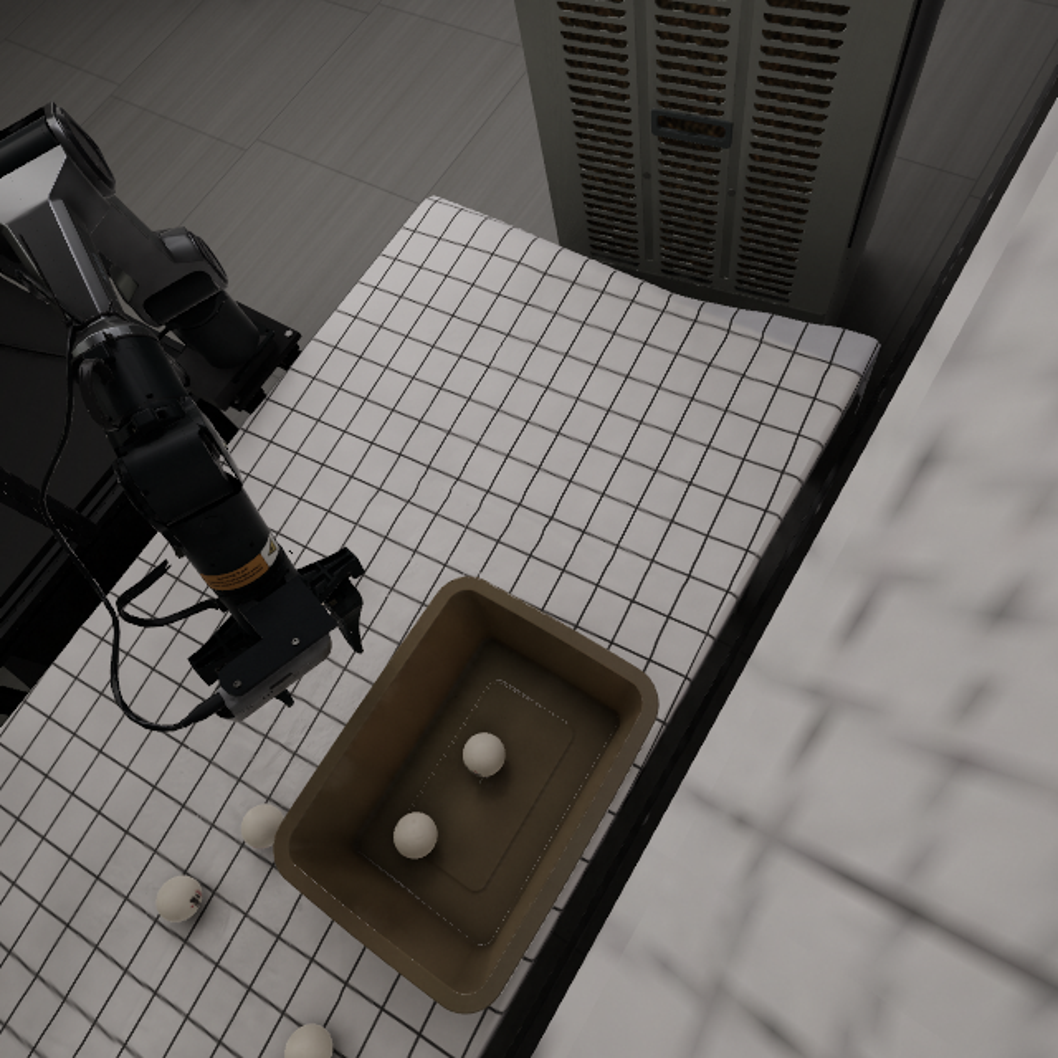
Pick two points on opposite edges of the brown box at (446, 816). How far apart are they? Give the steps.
Real size: about 30.6 cm
Edge pixels: (367, 948), (562, 623)
Apparent size = sqrt((562 - 367)^2 + (948 - 623)^2) = 379 px
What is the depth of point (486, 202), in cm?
204.3
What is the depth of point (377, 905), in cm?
67.7
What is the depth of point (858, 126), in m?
0.85
